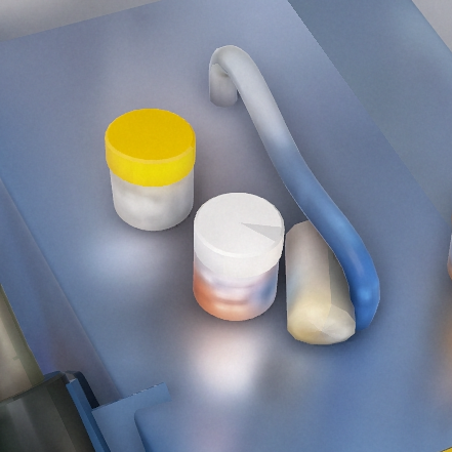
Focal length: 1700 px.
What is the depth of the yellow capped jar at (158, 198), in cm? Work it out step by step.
Physical size ≈ 2.9 cm
Edges: (113, 200), (193, 198)
Size in pixels = √((193 − 113)² + (200 − 198)²) = 80 px
Depth = focal length × physical size / size in pixels = 1700 × 2.9 / 80 = 61.6 cm
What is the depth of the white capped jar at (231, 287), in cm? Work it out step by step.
Physical size ≈ 2.9 cm
Edges: (192, 282), (275, 293)
Size in pixels = √((275 − 192)² + (293 − 282)²) = 84 px
Depth = focal length × physical size / size in pixels = 1700 × 2.9 / 84 = 58.7 cm
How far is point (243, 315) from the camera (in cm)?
60.0
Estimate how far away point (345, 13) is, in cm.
71.1
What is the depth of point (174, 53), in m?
0.685
